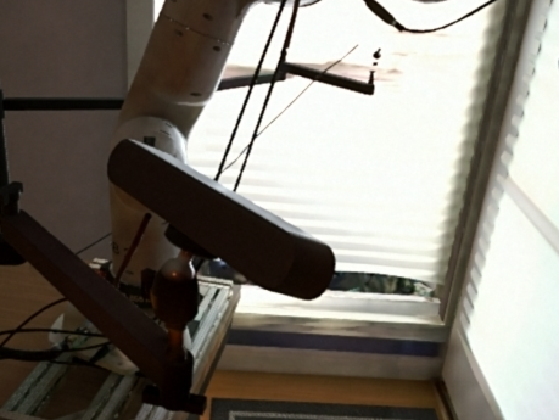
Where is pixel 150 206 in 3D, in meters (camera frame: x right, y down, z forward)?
(-0.073, -0.002, 0.372)

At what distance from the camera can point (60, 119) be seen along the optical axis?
1.934 meters

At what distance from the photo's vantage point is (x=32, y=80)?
1.884 meters

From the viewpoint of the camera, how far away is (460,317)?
7.143 feet

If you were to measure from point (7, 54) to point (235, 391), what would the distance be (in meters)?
1.269

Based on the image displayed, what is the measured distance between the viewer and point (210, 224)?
33.5cm

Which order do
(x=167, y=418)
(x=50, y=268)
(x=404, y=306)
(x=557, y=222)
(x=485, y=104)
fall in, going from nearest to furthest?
(x=50, y=268)
(x=167, y=418)
(x=557, y=222)
(x=485, y=104)
(x=404, y=306)

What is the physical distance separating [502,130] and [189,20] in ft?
4.388

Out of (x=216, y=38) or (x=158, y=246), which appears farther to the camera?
(x=158, y=246)

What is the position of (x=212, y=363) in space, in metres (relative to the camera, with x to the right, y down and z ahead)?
(-0.124, 0.284, 1.222)

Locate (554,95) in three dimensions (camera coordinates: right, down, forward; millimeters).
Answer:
(647, -269, 1652)

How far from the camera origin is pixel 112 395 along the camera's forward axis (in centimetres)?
97.7

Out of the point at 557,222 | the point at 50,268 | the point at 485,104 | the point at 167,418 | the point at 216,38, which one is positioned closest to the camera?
the point at 50,268

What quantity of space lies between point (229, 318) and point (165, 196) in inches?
37.58

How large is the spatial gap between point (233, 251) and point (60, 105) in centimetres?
109.9

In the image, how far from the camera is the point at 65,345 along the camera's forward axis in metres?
0.996

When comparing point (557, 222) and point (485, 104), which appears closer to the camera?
point (557, 222)

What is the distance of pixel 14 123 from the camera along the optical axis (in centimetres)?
193.0

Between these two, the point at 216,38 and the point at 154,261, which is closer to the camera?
the point at 216,38

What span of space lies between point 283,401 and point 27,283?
111.6cm

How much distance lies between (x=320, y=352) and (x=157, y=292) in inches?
78.93

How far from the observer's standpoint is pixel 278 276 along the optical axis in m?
0.297

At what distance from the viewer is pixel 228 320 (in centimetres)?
128.5
